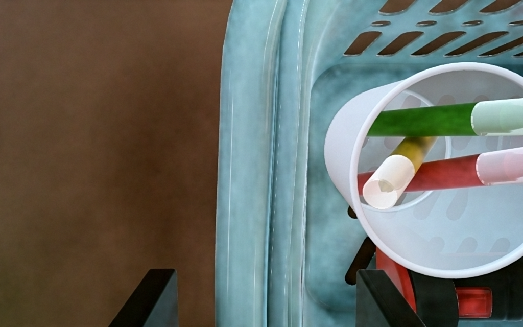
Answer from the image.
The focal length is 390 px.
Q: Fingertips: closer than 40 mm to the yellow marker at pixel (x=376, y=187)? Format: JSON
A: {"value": false}
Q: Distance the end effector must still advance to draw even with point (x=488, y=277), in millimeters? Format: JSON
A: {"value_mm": 86}
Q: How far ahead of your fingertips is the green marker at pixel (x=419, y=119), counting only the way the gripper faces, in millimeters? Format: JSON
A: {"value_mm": 89}
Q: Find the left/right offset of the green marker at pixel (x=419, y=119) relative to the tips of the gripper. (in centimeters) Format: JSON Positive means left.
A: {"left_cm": -8}
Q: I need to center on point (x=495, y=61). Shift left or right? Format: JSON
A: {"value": "right"}
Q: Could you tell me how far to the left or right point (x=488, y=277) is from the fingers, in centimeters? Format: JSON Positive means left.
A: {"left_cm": -11}
